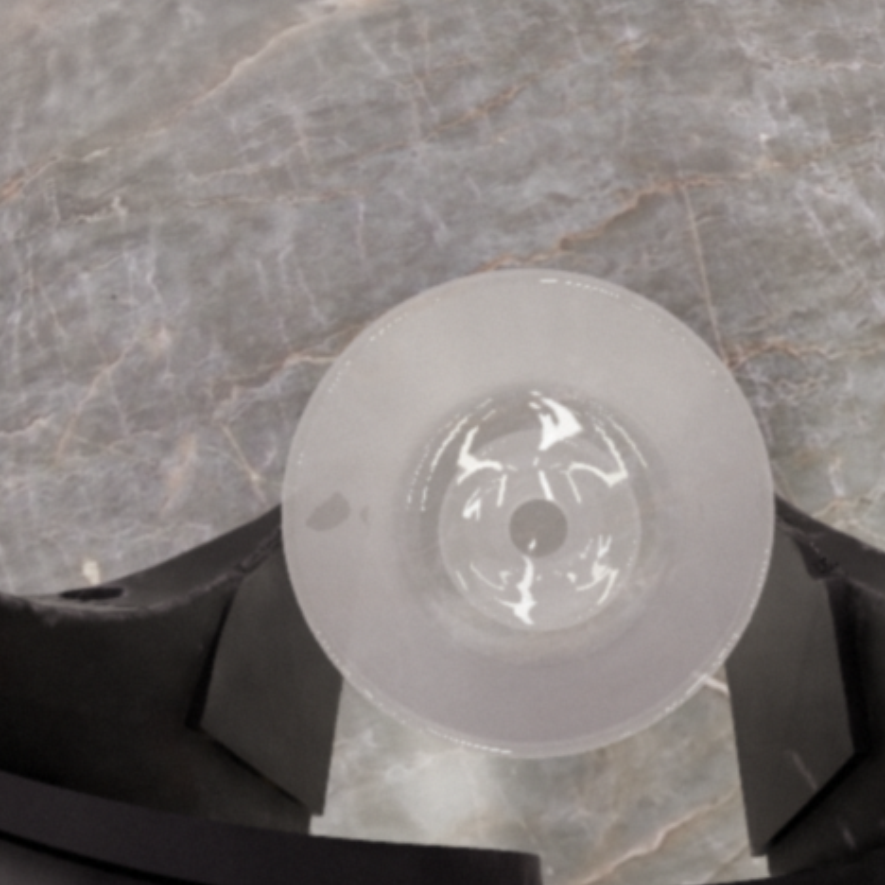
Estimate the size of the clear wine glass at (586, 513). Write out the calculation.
True size: about 6.7 cm
Endpoints: (281, 513), (772, 513)
Size in pixels = 772 - 281 = 491 px
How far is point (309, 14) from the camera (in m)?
0.259
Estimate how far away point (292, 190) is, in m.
0.245
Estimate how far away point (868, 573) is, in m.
0.084
